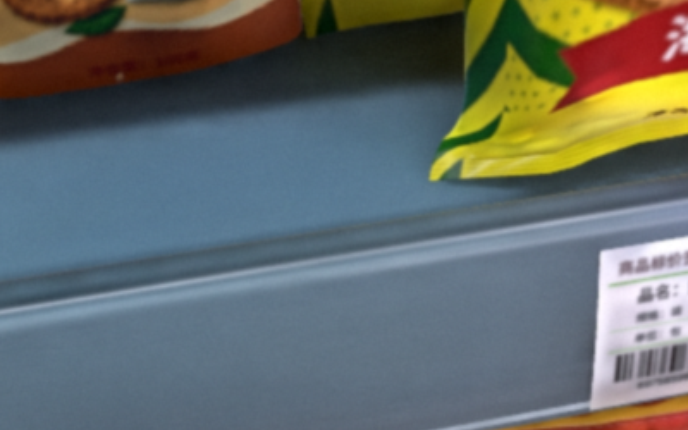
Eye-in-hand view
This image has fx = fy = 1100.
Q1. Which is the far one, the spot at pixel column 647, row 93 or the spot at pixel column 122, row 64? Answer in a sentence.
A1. Of the spot at pixel column 647, row 93 and the spot at pixel column 122, row 64, the camera is farther from the spot at pixel column 122, row 64.

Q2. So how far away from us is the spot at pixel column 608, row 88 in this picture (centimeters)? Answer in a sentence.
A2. The camera sees the spot at pixel column 608, row 88 at a depth of 20.9 cm.

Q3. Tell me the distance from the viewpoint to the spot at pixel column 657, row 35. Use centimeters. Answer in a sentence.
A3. The distance from the camera to the spot at pixel column 657, row 35 is 20.3 cm.

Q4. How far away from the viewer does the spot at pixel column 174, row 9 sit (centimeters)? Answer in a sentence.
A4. Relative to the camera, the spot at pixel column 174, row 9 sits at a depth of 24.4 cm.

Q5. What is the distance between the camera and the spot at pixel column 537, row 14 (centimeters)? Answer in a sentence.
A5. From the lens, the spot at pixel column 537, row 14 is about 20.1 cm away.

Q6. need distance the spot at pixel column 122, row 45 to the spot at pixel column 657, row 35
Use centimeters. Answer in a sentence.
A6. In the real scene, the spot at pixel column 122, row 45 and the spot at pixel column 657, row 35 are separated by 11.6 cm, point to point.

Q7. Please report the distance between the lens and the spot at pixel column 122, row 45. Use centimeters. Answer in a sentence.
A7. The distance from the camera to the spot at pixel column 122, row 45 is 24.8 cm.

